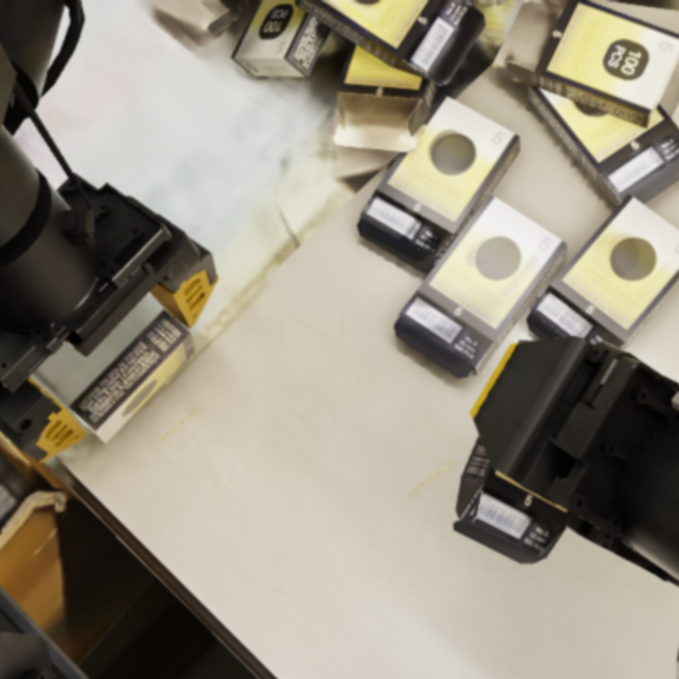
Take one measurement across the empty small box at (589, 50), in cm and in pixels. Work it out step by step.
Real span ≈ 5.3 cm
Edge pixels: (572, 100), (605, 7)
Apparent span = √((605 − 572)² + (100 − 7)²) = 99 px
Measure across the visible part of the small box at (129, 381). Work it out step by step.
Real span ≈ 6.6 cm
Edge pixels: (87, 426), (182, 326)
Apparent span = √((182 − 87)² + (426 − 326)²) = 138 px
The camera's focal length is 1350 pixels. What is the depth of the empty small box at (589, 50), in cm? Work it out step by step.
Distance = focal length × real span ÷ apparent span = 1350 × 5.3 ÷ 99 = 72.3 cm
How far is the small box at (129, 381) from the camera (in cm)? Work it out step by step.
Distance = focal length × real span ÷ apparent span = 1350 × 6.6 ÷ 138 = 64.6 cm
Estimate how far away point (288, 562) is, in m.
0.694
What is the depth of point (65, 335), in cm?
58.7
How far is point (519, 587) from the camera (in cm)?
68.4
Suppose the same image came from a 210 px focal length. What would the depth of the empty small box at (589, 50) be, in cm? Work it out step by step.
Distance = focal length × real span ÷ apparent span = 210 × 5.3 ÷ 99 = 11.2 cm
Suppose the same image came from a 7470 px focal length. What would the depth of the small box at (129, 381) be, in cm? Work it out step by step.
Distance = focal length × real span ÷ apparent span = 7470 × 6.6 ÷ 138 = 357.3 cm
